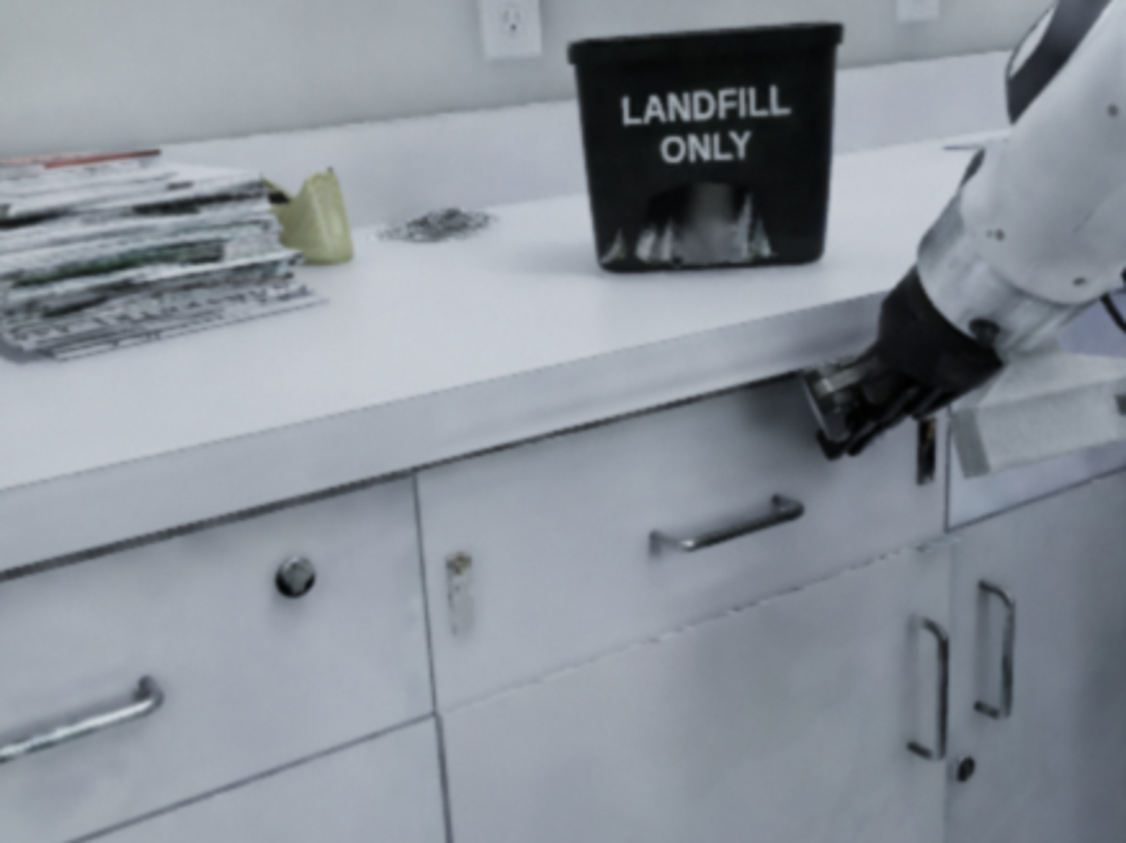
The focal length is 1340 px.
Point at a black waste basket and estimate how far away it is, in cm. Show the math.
Pixel: (640, 148)
Edges: (585, 159), (832, 141)
Apparent size = √((832 − 585)² + (159 − 141)²) = 248 px
Physical size ≈ 17.0 cm
Depth = focal length × physical size ÷ apparent size = 1340 × 17.0 ÷ 248 = 91.9 cm
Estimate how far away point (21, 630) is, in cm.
63.2
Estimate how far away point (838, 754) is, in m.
0.95
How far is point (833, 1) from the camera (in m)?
1.60
